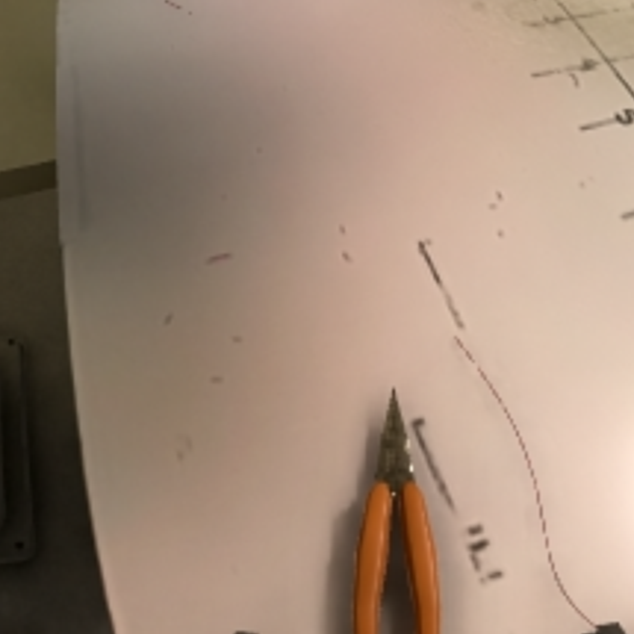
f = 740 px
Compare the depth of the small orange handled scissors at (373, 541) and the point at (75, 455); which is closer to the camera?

The small orange handled scissors at (373, 541)

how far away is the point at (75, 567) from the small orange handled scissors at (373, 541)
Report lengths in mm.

395 millimetres

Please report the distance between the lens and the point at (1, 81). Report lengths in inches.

43.0 inches

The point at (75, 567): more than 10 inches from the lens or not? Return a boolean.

True

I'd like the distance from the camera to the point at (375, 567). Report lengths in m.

0.163 metres

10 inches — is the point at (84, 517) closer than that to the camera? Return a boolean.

False

